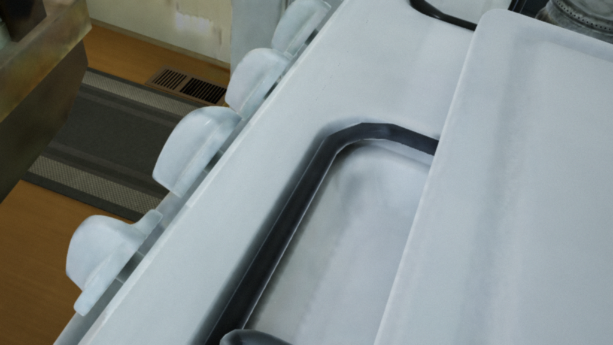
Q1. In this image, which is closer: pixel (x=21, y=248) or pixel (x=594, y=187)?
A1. pixel (x=594, y=187)

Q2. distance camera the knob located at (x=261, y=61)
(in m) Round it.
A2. 0.27 meters

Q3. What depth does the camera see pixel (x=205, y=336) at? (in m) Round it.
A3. 0.12 meters

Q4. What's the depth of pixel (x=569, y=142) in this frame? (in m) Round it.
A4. 0.13 meters

